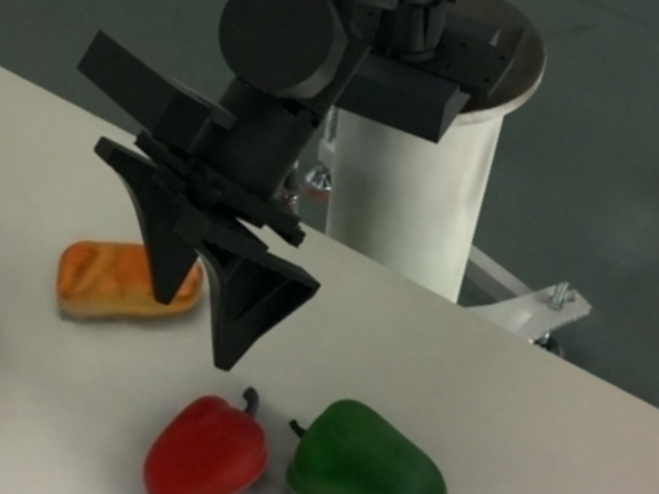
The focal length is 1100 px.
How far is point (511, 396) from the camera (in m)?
0.79
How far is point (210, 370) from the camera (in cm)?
80.5
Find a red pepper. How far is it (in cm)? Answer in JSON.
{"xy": [228, 455], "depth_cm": 70.0}
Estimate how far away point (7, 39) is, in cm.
245.0
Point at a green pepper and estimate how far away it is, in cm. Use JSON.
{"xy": [371, 461], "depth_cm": 67.9}
